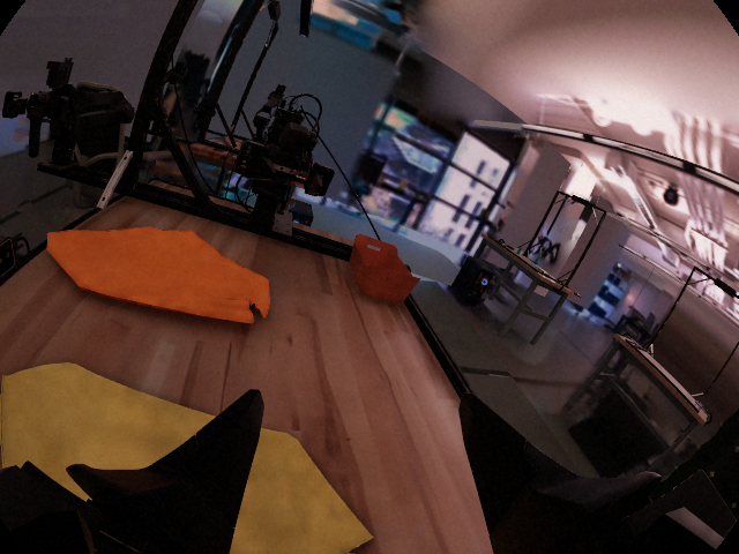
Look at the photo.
> Is it an upward or downward move in the gripper's image to point at the spot at pixel (345, 541)? Answer in JSON.
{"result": "down"}
> Is it an upward or downward move in the gripper's image to point at the spot at pixel (265, 413)? Answer in JSON.
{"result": "down"}
> How far are the pincers' tips from the spot at pixel (104, 316) (cm)? Answer in JSON.
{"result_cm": 36.2}
> Side of the spot at pixel (265, 413) with respect to the end effector: left or right? Answer in JSON.
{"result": "left"}
> How much lateral travel brings the tool tip in line with the spot at pixel (345, 541) (cm)? Answer in JSON. Positive means right.
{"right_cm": -1.7}
> Distance of the spot at pixel (265, 413) from the lens (cm)? Answer in JSON.
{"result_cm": 29.0}
> how far in front of the tool tip is the spot at pixel (345, 541), along the approach
I need it in cm. Answer in JSON.
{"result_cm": 0.7}
